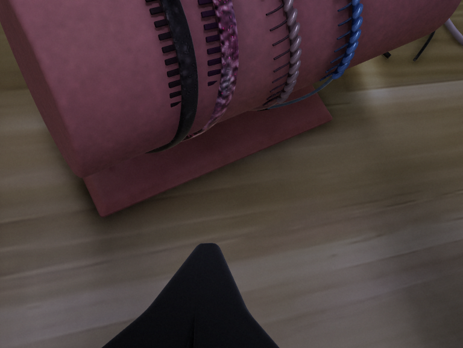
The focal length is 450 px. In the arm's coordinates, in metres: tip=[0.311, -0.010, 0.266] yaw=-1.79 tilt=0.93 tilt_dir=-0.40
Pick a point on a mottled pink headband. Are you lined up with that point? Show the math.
Mottled pink headband: at (225, 16)
Going straight down, the gripper lands at: (144, 327)
Offset right in the picture ≈ 0.016 m
Offset up in the picture ≈ 0.125 m
Picture right, in the arm's axes = (cos(yaw), sin(yaw)) = (cos(-1.79), sin(-1.79)) = (-0.217, -0.976)
Picture up, in the arm's axes = (-sin(yaw), cos(yaw)) = (0.976, -0.217)
Move = offset right × picture right + offset up × picture up = 0.016 × (-0.217, -0.976) + 0.125 × (0.976, -0.217) = (0.119, -0.043) m
New position = tip + move = (0.311, -0.010) + (0.119, -0.043) = (0.430, -0.053) m
Distance to move = √(0.119² + (-0.043)²) = 0.127 m
Lined up (within 0.02 m)? 0.127 ≥ 0.02, so no
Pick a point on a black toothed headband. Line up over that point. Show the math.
Black toothed headband: at (182, 45)
Going straight down, the gripper lands at: (144, 327)
Offset right in the picture ≈ -0.002 m
Offset up in the picture ≈ 0.108 m
Picture right, in the arm's axes = (cos(yaw), sin(yaw)) = (cos(-1.79), sin(-1.79)) = (-0.217, -0.976)
Picture up, in the arm's axes = (-sin(yaw), cos(yaw)) = (0.976, -0.217)
Move = offset right × picture right + offset up × picture up = -0.002 × (-0.217, -0.976) + 0.108 × (0.976, -0.217) = (0.106, -0.021) m
New position = tip + move = (0.311, -0.010) + (0.106, -0.021) = (0.417, -0.031) m
Distance to move = √(0.106² + (-0.021)²) = 0.108 m
Lined up before moving (within 0.02 m)? 0.108 ≥ 0.02, so no
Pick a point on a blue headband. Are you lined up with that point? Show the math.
Blue headband: at (356, 23)
Going straight down, the gripper lands at: (144, 327)
Offset right in the picture ≈ 0.095 m
Offset up in the picture ≈ 0.149 m
Picture right, in the arm's axes = (cos(yaw), sin(yaw)) = (cos(-1.79), sin(-1.79)) = (-0.217, -0.976)
Picture up, in the arm's axes = (-sin(yaw), cos(yaw)) = (0.976, -0.217)
Move = offset right × picture right + offset up × picture up = 0.095 × (-0.217, -0.976) + 0.149 × (0.976, -0.217) = (0.125, -0.125) m
New position = tip + move = (0.311, -0.010) + (0.125, -0.125) = (0.436, -0.135) m
Distance to move = √(0.125² + (-0.125)²) = 0.177 m
Lined up (within 0.02 m)? 0.177 ≥ 0.02, so no
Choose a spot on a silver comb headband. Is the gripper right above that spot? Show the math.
Silver comb headband: at (293, 62)
Going straight down, the gripper lands at: (144, 327)
Offset right in the picture ≈ 0.060 m
Offset up in the picture ≈ 0.126 m
Picture right, in the arm's axes = (cos(yaw), sin(yaw)) = (cos(-1.79), sin(-1.79)) = (-0.217, -0.976)
Picture up, in the arm's axes = (-sin(yaw), cos(yaw)) = (0.976, -0.217)
Move = offset right × picture right + offset up × picture up = 0.060 × (-0.217, -0.976) + 0.126 × (0.976, -0.217) = (0.110, -0.086) m
New position = tip + move = (0.311, -0.010) + (0.110, -0.086) = (0.421, -0.096) m
Distance to move = √(0.110² + (-0.086)²) = 0.140 m
Lined up (within 0.02 m)? 0.140 ≥ 0.02, so no
